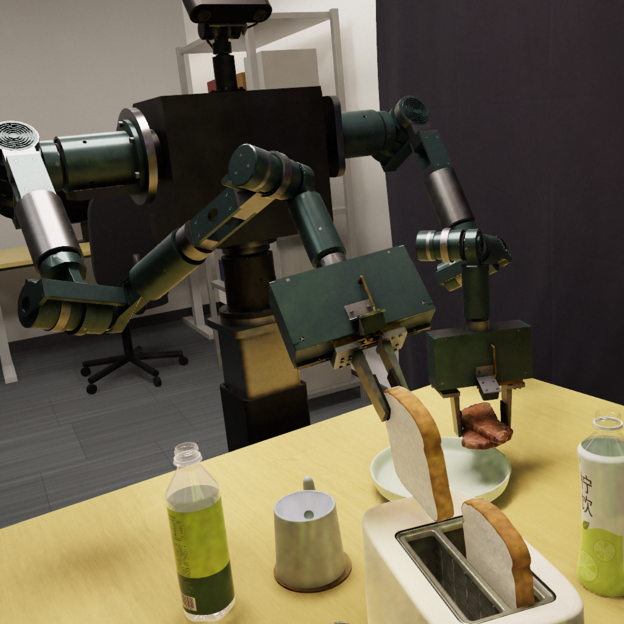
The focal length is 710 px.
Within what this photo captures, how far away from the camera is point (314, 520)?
0.85 metres

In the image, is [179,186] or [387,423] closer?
[387,423]

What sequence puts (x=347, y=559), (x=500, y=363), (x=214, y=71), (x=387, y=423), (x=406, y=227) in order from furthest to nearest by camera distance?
(x=406, y=227), (x=214, y=71), (x=500, y=363), (x=347, y=559), (x=387, y=423)

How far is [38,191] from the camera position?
1.01 metres

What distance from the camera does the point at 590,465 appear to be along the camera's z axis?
0.78 metres

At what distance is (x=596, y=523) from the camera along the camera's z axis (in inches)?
31.36

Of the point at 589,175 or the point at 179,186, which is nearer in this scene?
the point at 179,186

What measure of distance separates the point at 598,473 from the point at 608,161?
1.15m

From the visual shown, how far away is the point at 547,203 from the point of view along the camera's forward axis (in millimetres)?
1902

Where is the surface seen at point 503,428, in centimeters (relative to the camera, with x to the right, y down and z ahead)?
(28.5, 17.4, 106.0)

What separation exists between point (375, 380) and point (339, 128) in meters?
0.79

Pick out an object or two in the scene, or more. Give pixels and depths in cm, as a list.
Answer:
- brown steak (482, 444): 105.0 cm
- mug (311, 543): 85.7 cm
- bread slice (409, 442): 64.6 cm
- brown round coaster (348, 568): 90.1 cm

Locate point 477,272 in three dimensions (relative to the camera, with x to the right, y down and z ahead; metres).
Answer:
(0.241, -0.057, 1.035)

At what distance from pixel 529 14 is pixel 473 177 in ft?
1.58

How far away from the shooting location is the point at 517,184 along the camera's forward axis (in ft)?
6.55

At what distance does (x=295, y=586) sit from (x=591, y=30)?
1.46 meters

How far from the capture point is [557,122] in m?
1.82

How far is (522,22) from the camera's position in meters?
1.88
